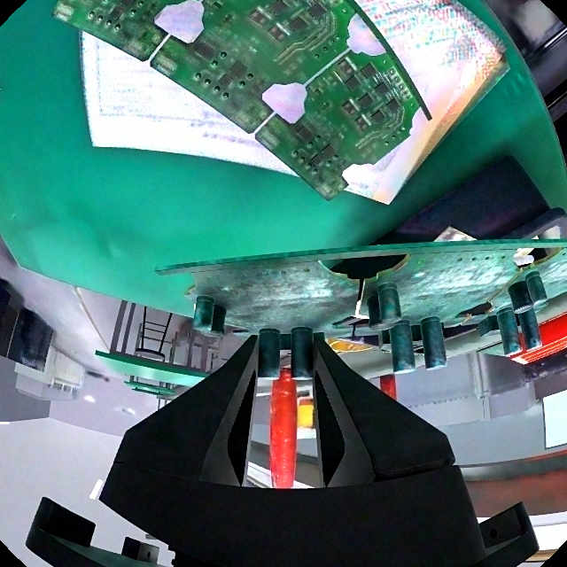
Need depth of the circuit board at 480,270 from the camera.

approximately 6.7 centimetres

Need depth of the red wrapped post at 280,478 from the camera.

approximately 55.8 centimetres

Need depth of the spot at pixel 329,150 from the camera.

approximately 12.1 centimetres

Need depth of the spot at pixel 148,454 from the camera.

approximately 3.8 centimetres

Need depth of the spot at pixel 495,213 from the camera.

approximately 13.5 centimetres

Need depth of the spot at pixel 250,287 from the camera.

approximately 8.1 centimetres

